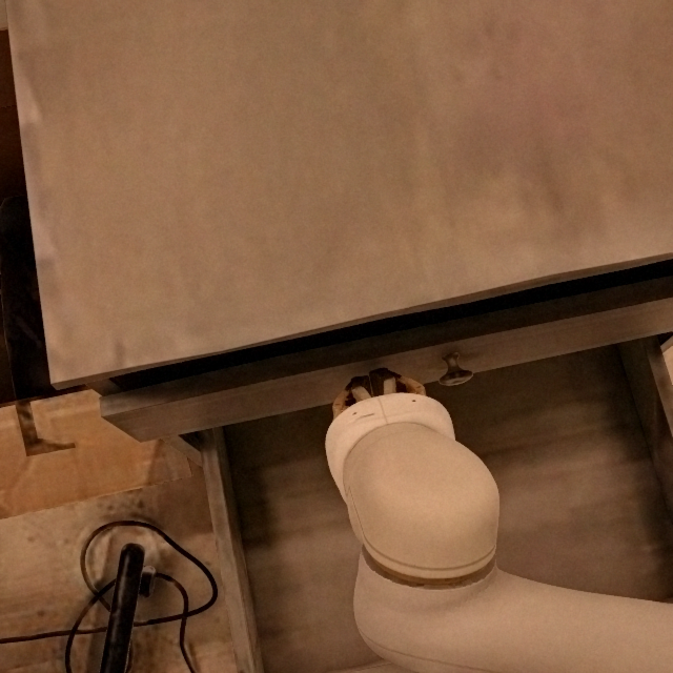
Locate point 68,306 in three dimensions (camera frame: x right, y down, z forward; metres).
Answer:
(-0.193, -0.022, 0.643)

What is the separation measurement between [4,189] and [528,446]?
0.937m

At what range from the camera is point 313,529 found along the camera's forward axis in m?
1.059

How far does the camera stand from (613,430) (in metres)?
1.077

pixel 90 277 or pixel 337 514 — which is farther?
pixel 337 514

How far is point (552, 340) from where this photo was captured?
814mm

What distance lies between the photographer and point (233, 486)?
107.6 centimetres

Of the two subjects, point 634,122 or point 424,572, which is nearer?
point 424,572

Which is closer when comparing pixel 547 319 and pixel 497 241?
pixel 497 241

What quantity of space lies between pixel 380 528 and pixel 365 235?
0.794 ft

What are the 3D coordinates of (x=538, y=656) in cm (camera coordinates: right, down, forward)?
(10.5, 16.7, 46.4)

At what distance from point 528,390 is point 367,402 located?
1.627 ft

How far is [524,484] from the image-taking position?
41.87 inches

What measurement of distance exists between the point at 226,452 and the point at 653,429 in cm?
50.7

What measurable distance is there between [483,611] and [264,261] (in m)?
0.292

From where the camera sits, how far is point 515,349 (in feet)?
2.694

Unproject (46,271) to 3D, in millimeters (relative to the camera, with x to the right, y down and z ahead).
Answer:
(-211, -47, 651)

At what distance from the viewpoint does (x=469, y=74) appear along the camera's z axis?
68.1cm

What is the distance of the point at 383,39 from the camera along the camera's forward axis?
27.26 inches

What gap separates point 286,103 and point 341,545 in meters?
0.566

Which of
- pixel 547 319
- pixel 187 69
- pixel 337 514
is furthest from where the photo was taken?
pixel 337 514

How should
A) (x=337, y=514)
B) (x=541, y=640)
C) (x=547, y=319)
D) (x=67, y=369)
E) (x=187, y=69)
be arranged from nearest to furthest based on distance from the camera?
(x=541, y=640)
(x=67, y=369)
(x=187, y=69)
(x=547, y=319)
(x=337, y=514)

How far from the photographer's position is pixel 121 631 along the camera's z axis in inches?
51.54
